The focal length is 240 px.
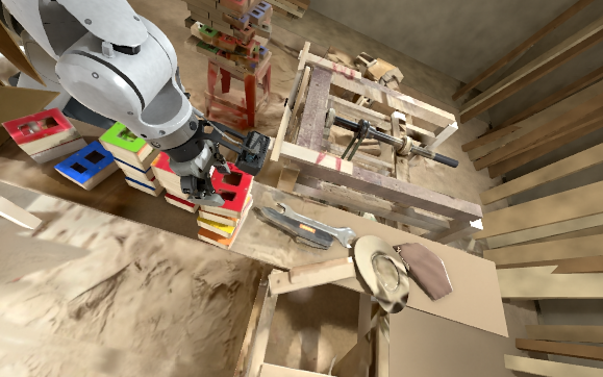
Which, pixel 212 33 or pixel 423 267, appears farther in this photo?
pixel 212 33

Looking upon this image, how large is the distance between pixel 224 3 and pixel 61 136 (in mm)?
951

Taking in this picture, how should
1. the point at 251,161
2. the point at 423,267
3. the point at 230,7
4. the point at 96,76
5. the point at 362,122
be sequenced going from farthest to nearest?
the point at 230,7
the point at 362,122
the point at 423,267
the point at 251,161
the point at 96,76

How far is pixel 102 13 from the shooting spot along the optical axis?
233mm

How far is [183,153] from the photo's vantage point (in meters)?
0.360

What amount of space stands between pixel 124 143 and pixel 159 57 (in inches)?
13.99

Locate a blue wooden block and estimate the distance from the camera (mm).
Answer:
[86, 165], 655 mm

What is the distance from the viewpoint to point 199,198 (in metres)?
0.424

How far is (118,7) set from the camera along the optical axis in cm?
24.4

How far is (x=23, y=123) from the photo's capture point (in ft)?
2.064

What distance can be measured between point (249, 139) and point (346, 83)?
92.5 centimetres

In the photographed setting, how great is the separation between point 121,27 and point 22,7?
96mm

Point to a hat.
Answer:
(382, 283)

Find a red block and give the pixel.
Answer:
[23, 131]

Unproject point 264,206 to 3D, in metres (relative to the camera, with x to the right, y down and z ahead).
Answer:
(-0.109, 0.056, 0.735)

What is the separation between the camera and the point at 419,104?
3.904 ft

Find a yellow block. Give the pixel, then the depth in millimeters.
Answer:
(222,227), 550 millimeters

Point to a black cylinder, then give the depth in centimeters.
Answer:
(361,129), 99.9 centimeters

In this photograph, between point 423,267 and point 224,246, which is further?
point 423,267

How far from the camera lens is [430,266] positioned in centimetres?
77.0

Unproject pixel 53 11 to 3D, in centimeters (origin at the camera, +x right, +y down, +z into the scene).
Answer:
(-24.1, -17.3, 25.0)

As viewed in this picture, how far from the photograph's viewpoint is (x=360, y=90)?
3.816 ft
